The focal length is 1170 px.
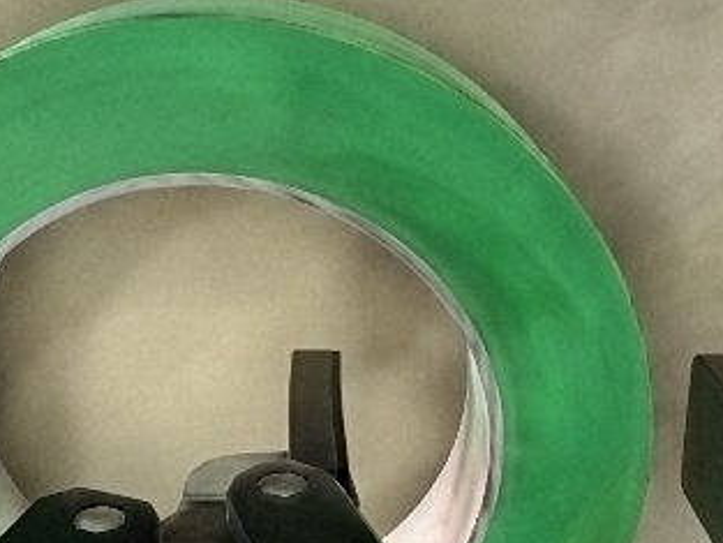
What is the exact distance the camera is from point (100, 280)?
17.5 centimetres

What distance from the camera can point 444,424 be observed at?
0.604 feet

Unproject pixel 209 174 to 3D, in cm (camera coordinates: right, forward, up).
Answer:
(-1.9, 14.4, 1.2)

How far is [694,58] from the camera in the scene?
16.7cm

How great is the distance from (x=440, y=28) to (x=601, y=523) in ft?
0.234

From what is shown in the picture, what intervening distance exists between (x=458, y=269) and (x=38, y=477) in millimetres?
81

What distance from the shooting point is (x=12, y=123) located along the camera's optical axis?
14.1cm

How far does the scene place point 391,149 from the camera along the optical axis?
0.144m

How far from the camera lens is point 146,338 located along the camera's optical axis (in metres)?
0.178

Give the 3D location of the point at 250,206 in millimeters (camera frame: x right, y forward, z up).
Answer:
(-17, 172, 10)

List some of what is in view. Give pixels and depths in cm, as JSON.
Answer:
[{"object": "green tape", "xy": [179, 70], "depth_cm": 14.0}]

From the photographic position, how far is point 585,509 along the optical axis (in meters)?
0.160

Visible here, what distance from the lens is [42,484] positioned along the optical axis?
0.609 ft
